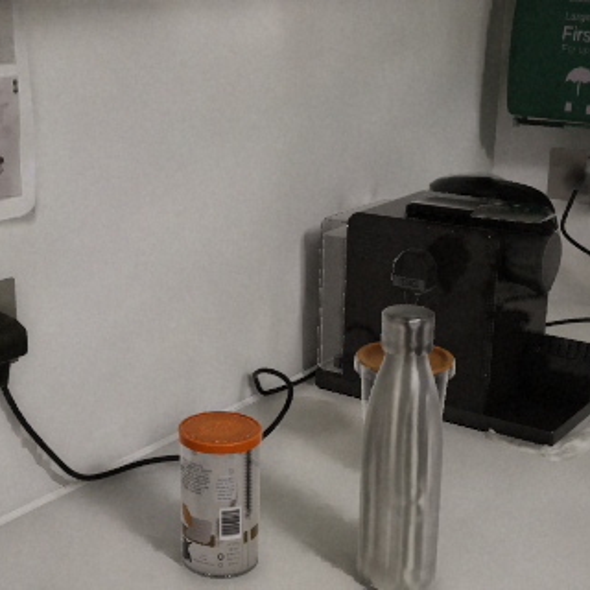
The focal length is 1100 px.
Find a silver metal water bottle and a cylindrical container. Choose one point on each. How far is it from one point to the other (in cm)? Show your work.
Silver metal water bottle: pixel (404, 526), depth ≈ 93.8 cm
Cylindrical container: pixel (207, 531), depth ≈ 97.9 cm
Gap across the image ≈ 16.7 cm
Depth gap = 97.9 - 93.8 = 4.1 cm
Distance = √(gap across the image² + depth gap²) = √(16.7² + 4.1²) = 17.2 cm
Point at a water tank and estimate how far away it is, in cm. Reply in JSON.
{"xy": [332, 260], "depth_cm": 138.0}
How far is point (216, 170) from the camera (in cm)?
126.1
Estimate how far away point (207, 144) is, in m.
1.24
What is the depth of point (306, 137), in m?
1.39
